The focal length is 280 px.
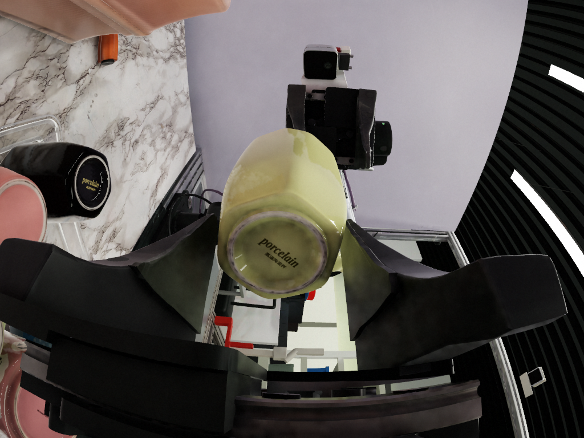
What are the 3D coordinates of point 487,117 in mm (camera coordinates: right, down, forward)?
(616, -321, 690)

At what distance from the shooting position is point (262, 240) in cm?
12.9

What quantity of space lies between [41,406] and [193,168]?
0.722 meters

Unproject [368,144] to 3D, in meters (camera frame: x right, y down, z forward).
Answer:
(0.073, -0.071, 0.254)

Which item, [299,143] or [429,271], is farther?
[299,143]

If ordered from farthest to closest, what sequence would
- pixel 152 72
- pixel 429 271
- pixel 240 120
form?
pixel 240 120, pixel 152 72, pixel 429 271

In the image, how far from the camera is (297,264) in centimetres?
13.4

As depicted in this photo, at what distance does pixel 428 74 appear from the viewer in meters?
0.635

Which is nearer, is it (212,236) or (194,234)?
(194,234)

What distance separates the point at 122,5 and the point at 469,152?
0.959 meters

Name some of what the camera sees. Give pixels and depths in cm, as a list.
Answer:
- yellow-green mug (303,184): 12.5 cm

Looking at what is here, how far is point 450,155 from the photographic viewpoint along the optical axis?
792 mm

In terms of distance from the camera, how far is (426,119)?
0.722 meters

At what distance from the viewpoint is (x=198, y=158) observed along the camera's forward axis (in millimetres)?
800

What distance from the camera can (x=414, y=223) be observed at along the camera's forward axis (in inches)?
38.53

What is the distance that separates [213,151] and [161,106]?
315 mm

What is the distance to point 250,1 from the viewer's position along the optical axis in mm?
534

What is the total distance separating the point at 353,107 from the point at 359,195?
0.618m
